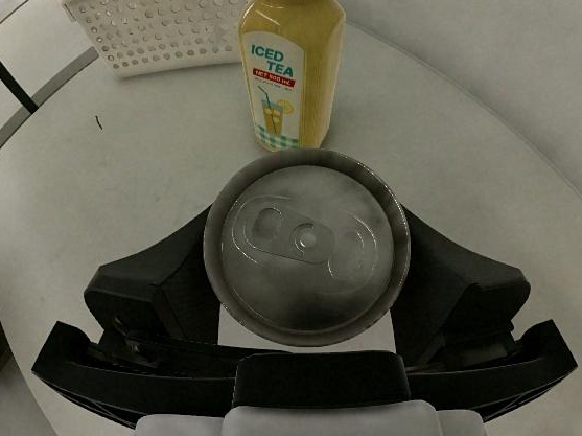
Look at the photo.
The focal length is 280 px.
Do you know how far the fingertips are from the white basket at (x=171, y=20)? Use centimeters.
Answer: 26.1 centimeters.
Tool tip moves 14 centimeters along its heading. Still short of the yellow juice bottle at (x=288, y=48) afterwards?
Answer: Nope.
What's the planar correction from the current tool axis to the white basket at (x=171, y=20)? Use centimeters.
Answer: 14.0 centimeters to the left, 10.5 centimeters up.
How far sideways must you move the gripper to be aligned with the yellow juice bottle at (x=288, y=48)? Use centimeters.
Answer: 0.9 centimeters to the left.
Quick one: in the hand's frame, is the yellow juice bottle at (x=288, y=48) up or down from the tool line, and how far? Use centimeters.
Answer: 6.6 centimeters up.
